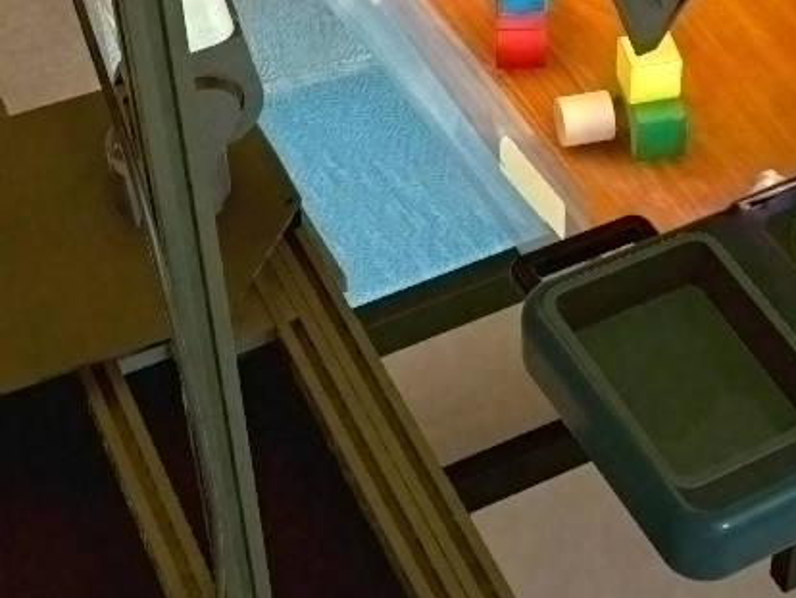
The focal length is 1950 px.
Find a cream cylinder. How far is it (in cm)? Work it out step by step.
Location: (597, 124)
Edge pixels: (555, 123), (614, 113)
Size in pixels = sqrt((614 - 555)^2 + (123 - 113)^2) = 60 px
Physical size ≈ 3.5 cm
Distance from the camera = focal length * physical size / size in pixels = 1950 * 3.5 / 60 = 113.8 cm
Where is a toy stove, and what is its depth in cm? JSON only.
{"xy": [762, 433], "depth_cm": 97.0}
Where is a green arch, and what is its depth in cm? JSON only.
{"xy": [660, 139], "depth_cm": 112.0}
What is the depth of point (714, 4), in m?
1.242
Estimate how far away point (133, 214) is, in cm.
103.3
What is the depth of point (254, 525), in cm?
84.6
